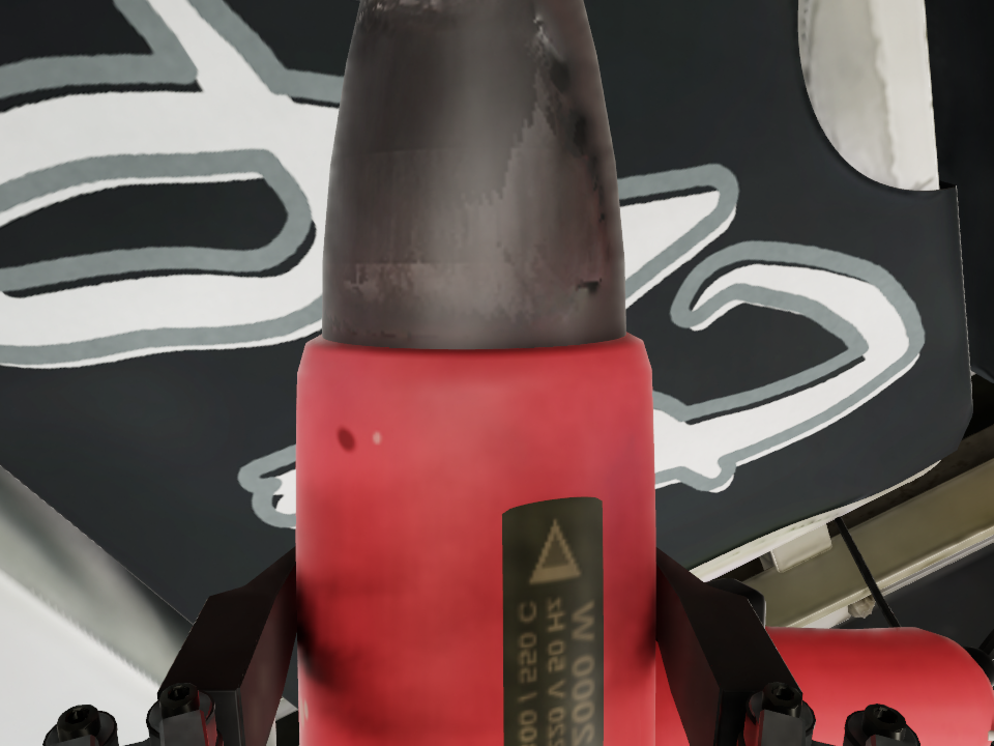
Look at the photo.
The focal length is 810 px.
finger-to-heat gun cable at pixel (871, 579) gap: 34.5 centimeters
